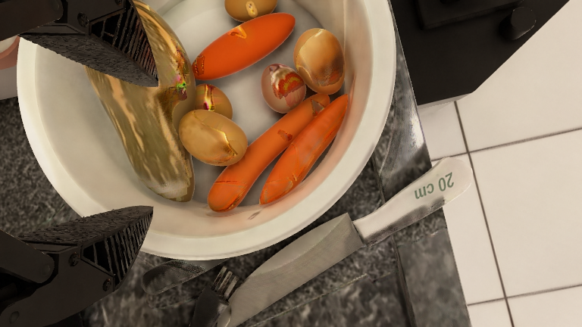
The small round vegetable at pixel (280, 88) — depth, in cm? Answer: Approx. 26.8 centimetres.
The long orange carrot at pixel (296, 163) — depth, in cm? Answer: Approx. 27.2 centimetres.
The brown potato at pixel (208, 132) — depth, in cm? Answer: Approx. 25.4 centimetres.
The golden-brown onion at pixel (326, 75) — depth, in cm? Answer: Approx. 26.5 centimetres.
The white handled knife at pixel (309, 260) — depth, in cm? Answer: Approx. 28.3 centimetres.
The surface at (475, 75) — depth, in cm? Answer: Approx. 74.9 centimetres.
